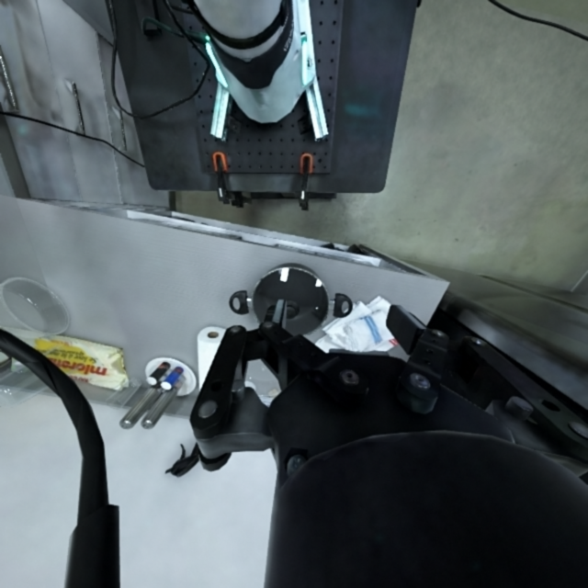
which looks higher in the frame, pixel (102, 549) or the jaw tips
The jaw tips
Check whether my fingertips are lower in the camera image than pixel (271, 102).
Yes
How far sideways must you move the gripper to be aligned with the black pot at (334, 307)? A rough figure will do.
Right by 0.08m
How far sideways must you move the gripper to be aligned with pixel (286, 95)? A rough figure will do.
Left by 0.06m
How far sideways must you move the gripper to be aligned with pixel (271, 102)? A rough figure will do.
Left by 0.09m
